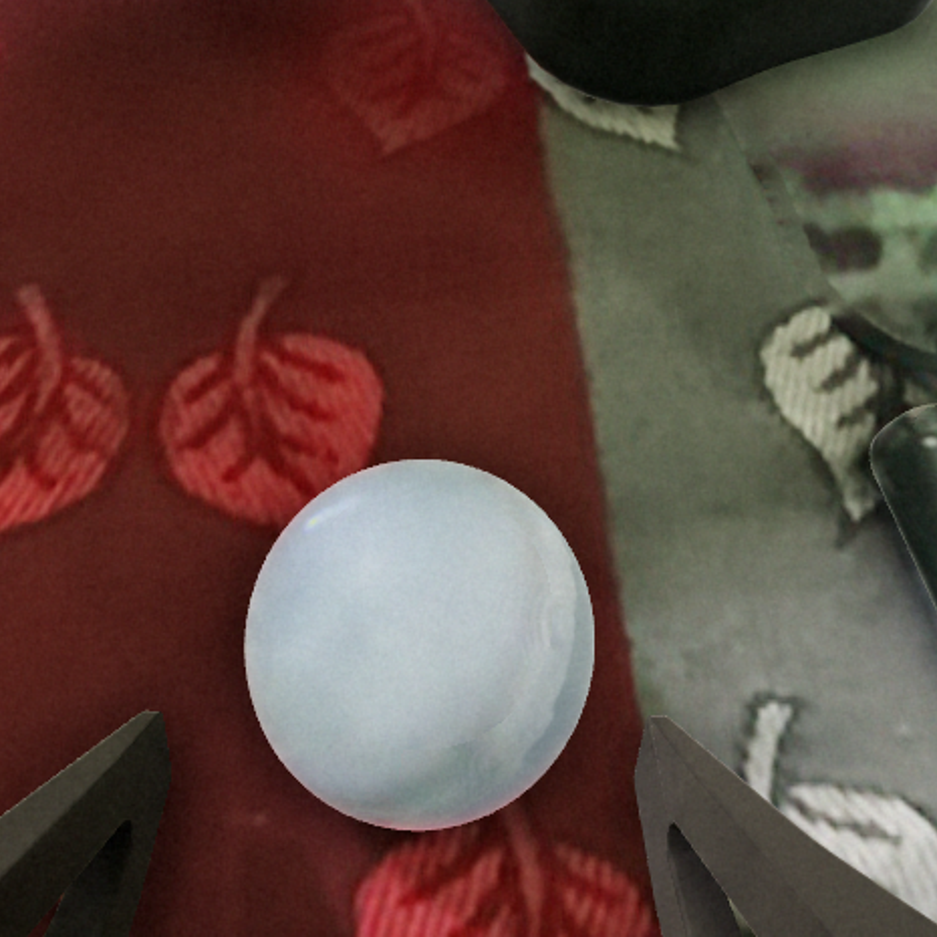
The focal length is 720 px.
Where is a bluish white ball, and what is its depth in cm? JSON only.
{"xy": [410, 621], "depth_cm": 9.7}
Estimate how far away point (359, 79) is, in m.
0.194
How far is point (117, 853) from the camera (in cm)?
9.8
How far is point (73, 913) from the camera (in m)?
0.093
